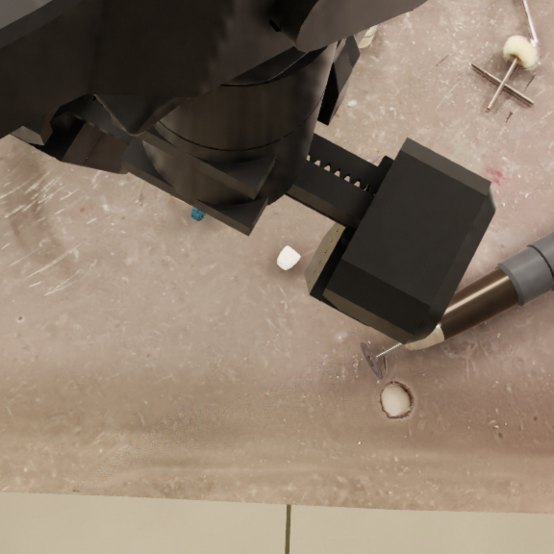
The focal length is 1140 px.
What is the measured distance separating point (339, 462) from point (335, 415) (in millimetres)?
24

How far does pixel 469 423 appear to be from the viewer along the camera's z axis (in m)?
0.575

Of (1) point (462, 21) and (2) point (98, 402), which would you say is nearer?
(2) point (98, 402)

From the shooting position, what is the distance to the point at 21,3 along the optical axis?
0.615 ft

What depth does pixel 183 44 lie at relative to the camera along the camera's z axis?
215 mm

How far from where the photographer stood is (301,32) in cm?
22.3

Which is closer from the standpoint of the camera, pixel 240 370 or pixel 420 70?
pixel 240 370

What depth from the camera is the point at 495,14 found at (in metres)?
0.628

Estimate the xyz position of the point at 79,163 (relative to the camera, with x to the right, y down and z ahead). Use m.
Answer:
(-0.073, -0.042, 0.424)

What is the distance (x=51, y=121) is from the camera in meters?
0.395

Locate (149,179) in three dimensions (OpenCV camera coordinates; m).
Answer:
(-0.042, -0.032, 0.377)

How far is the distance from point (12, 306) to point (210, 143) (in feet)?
0.943

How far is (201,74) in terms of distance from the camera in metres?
0.227

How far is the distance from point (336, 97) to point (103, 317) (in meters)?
0.247

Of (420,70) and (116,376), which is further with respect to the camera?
(420,70)

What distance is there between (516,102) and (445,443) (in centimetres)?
19.0

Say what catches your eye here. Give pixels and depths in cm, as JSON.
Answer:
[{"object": "cream felt polishing bur", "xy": [516, 53], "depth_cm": 60.4}]

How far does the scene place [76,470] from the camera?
557mm
